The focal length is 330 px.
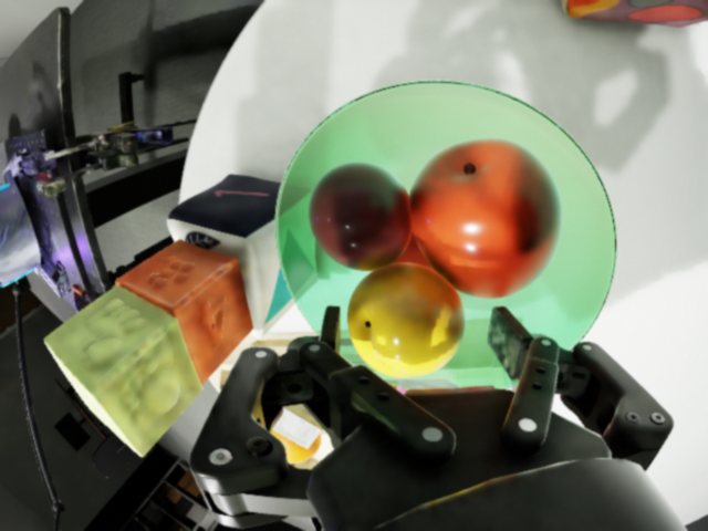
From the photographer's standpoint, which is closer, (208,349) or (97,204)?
(208,349)

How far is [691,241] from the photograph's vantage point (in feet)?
0.456

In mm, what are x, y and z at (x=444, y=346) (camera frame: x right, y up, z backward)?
(40, -36, -139)

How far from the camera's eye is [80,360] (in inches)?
4.15

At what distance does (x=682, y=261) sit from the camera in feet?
0.485

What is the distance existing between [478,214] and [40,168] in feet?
1.314

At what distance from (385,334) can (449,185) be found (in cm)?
6.8

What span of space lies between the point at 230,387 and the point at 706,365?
0.359 meters

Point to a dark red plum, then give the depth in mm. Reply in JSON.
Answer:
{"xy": [373, 205], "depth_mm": 136}

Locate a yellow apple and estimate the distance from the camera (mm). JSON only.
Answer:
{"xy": [412, 302], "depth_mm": 138}

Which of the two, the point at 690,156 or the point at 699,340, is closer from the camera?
the point at 690,156

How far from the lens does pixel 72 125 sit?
260 mm

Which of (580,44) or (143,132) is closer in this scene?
(580,44)

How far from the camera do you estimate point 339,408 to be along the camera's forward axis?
0.094m

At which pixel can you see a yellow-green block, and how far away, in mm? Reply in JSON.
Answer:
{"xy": [124, 381], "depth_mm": 110}

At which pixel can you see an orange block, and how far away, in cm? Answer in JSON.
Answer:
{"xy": [197, 303], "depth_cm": 15.2}

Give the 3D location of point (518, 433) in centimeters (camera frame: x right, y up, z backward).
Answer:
(4.0, -4.1, -6.7)

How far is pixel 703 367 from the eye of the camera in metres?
0.164

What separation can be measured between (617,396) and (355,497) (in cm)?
9.3

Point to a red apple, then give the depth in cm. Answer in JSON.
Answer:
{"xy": [501, 188], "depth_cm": 11.6}

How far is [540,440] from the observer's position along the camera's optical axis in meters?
0.064

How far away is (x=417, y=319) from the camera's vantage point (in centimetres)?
13.5
